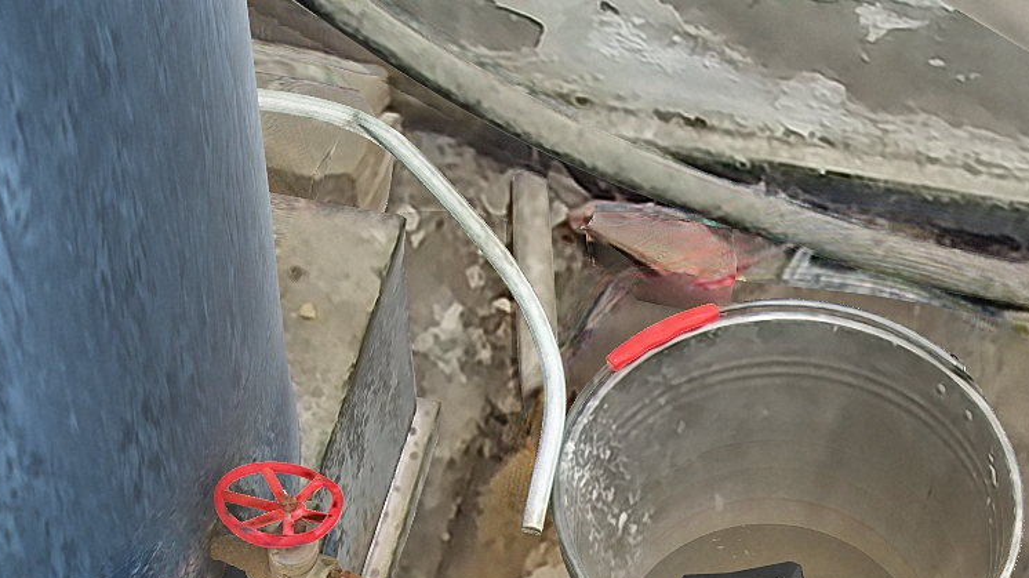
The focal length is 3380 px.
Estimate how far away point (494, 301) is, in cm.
291.2
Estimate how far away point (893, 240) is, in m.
2.85
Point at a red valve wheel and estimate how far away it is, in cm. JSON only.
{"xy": [327, 524], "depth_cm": 202.0}
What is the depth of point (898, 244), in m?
2.85
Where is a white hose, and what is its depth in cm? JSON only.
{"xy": [546, 357], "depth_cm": 243.5}
